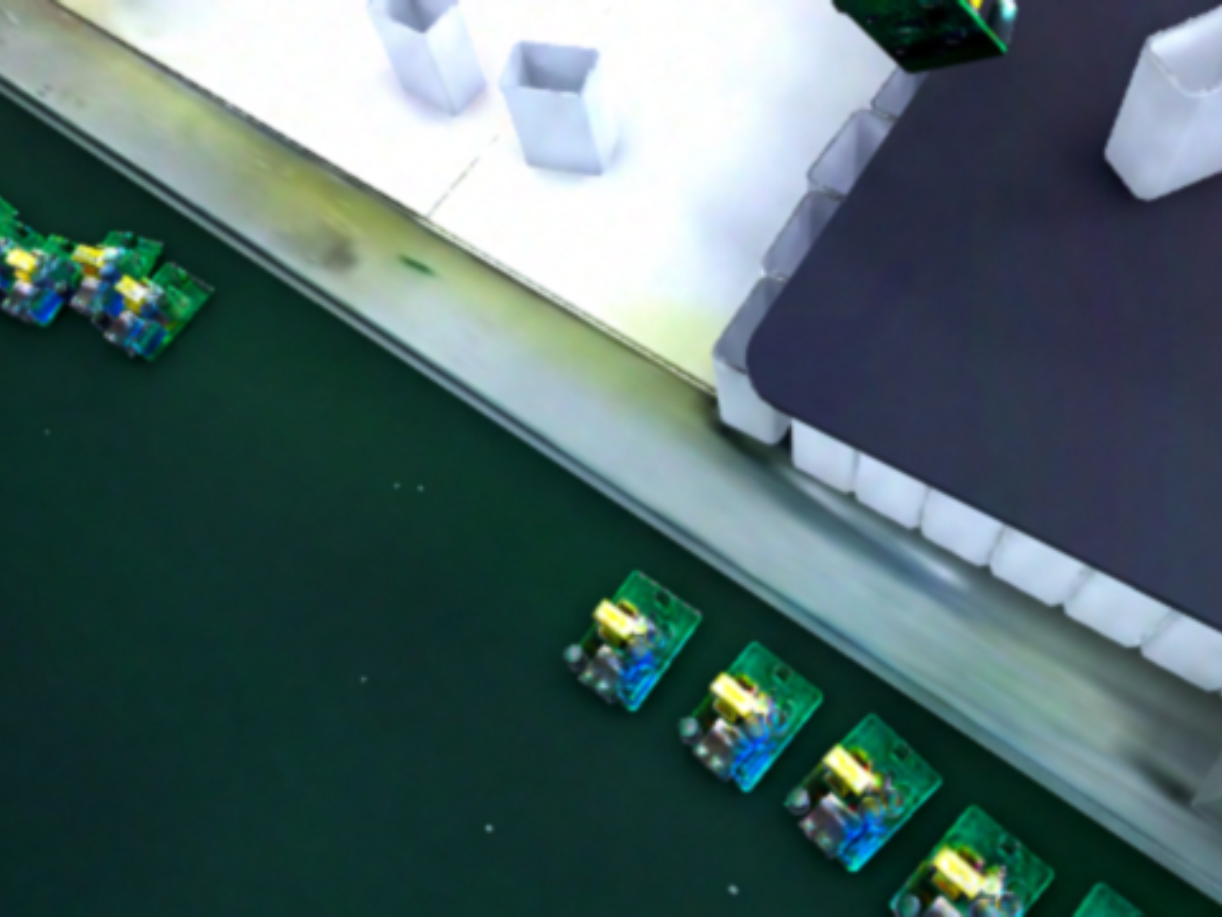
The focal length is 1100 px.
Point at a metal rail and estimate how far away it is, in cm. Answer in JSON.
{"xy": [920, 602], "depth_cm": 36.6}
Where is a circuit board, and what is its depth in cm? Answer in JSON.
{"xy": [869, 783], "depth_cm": 34.7}
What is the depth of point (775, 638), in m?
0.387
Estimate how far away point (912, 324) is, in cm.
34.4
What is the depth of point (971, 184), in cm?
36.1
